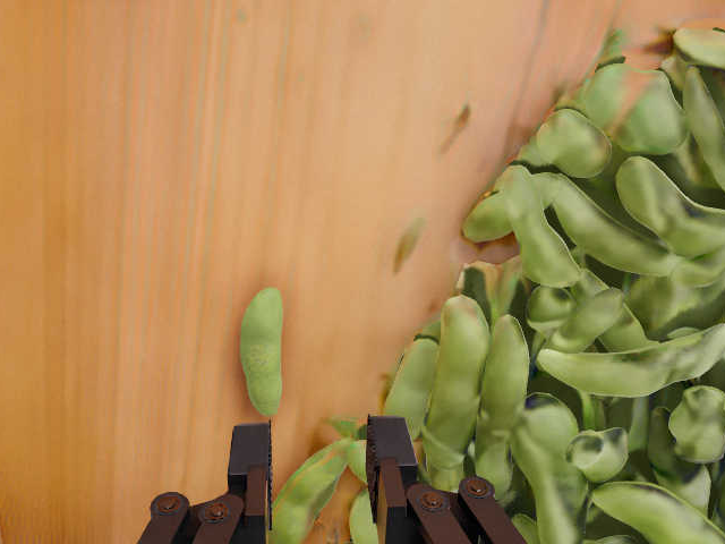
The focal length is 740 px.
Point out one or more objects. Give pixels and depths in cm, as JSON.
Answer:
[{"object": "green edamame pod", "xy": [252, 337], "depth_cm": 20.3}]

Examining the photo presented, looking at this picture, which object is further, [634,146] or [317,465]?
[317,465]

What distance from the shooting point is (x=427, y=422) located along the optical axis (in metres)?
0.210

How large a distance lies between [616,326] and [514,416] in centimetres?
3.6

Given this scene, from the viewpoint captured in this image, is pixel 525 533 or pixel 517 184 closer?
pixel 517 184

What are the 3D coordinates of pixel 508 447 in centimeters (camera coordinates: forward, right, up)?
(20.5, 4.0, -4.8)

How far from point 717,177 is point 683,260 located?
0.023 m

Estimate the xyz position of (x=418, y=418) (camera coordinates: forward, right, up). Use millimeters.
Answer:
(219, 17, -43)

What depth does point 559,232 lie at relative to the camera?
8.02 inches

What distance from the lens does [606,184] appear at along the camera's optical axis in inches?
8.04

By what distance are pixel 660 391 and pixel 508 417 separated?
52mm

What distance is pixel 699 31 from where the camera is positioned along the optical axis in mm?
185

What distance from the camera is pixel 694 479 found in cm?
19.7

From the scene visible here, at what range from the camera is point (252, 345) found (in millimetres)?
204

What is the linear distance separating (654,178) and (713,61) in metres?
0.034

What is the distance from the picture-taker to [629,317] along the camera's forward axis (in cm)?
19.7

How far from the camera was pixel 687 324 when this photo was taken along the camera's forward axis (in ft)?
0.661

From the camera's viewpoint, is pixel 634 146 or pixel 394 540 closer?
pixel 394 540
